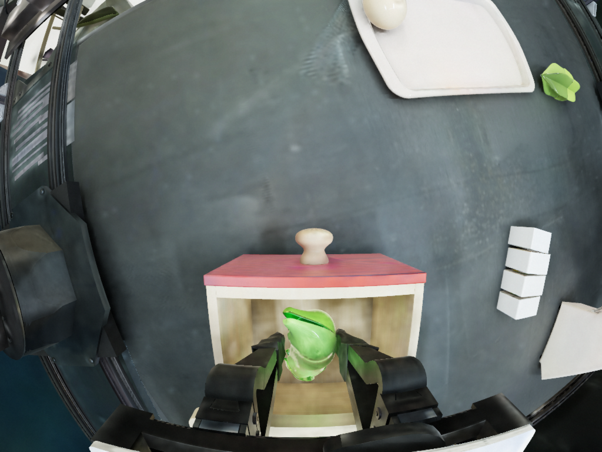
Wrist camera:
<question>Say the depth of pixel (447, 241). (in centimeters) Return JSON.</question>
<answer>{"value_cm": 21.8}</answer>
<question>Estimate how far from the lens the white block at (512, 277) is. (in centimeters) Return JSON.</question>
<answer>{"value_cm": 20.3}</answer>
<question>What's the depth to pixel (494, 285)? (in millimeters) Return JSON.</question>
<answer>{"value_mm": 221}</answer>
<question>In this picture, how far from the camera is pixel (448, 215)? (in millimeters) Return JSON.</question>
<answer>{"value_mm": 217}</answer>
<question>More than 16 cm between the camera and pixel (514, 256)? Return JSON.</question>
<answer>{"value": true}</answer>
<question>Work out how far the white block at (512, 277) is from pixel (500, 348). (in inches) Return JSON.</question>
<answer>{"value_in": 3.9}</answer>
